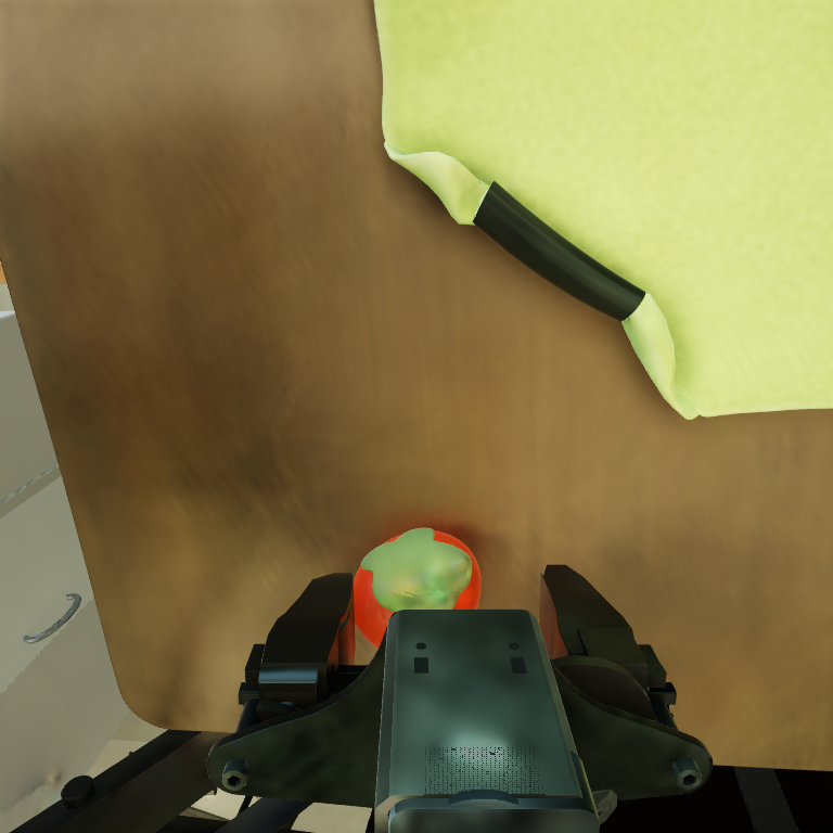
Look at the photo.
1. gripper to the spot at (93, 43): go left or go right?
To reach the spot at (93, 43), the hand has to go left.
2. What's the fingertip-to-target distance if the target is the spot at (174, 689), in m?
The Euclidean distance from the gripper fingertips to the spot at (174, 689) is 0.13 m.
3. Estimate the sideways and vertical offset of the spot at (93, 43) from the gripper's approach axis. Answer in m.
The alignment correction needed for the spot at (93, 43) in gripper coordinates is 0.09 m left and 0.15 m up.
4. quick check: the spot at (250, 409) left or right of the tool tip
Relative to my fingers, the spot at (250, 409) is on my left.
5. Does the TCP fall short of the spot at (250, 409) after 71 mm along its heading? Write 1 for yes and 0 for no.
0
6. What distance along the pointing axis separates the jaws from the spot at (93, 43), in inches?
In the pointing direction, the distance still to close between the jaws and the spot at (93, 43) is 1 in.
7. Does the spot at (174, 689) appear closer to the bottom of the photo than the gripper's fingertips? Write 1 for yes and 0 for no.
1.
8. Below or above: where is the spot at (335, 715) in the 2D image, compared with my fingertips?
The spot at (335, 715) appears below the fingertips in the 2D image.
